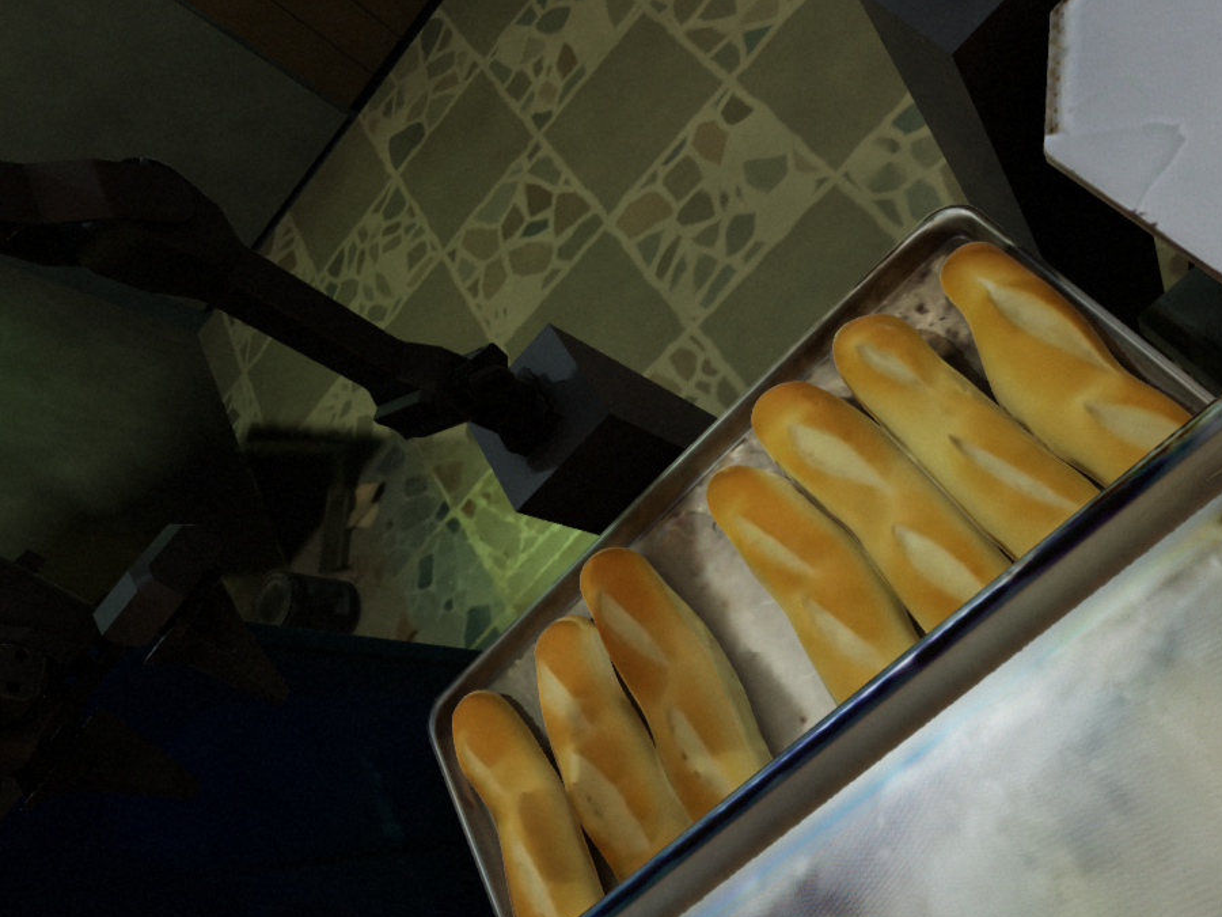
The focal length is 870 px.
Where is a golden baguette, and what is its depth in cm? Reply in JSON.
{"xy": [953, 567], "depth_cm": 56.0}
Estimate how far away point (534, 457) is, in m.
0.857
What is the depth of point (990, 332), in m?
0.590
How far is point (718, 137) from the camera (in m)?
2.039
